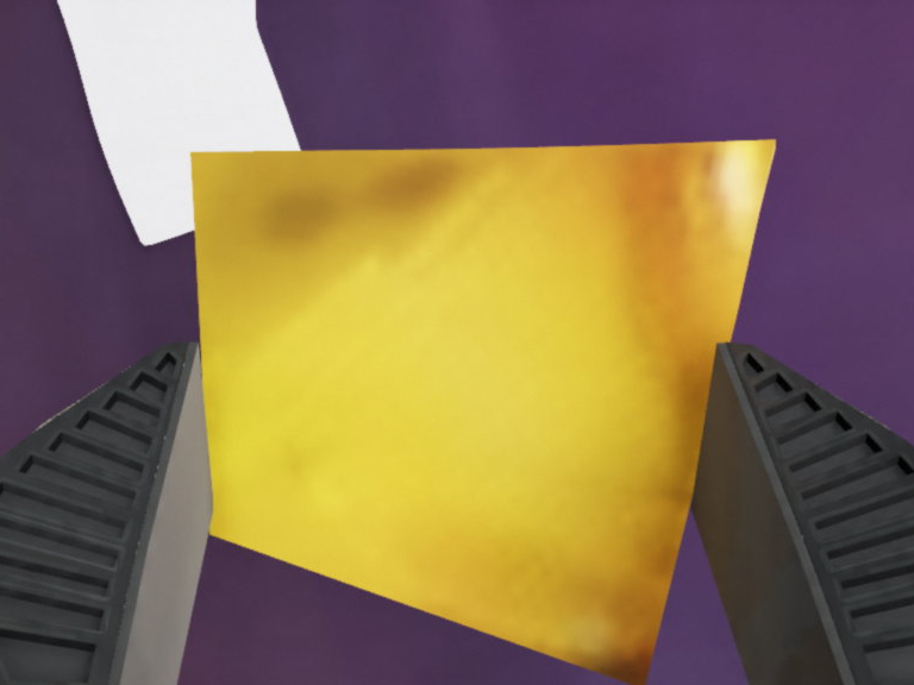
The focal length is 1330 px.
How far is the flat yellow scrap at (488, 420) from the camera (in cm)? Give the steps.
True size ≈ 6.7 cm
Edges: (483, 148), (493, 635)
Size in pixels = √((493 − 483)² + (635 − 148)²) = 487 px
Depth = focal length × true size / size in pixels = 1330 × 6.7 / 487 = 18.3 cm
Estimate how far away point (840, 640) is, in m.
0.125
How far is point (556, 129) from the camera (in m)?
0.284
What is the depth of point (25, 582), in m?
0.132
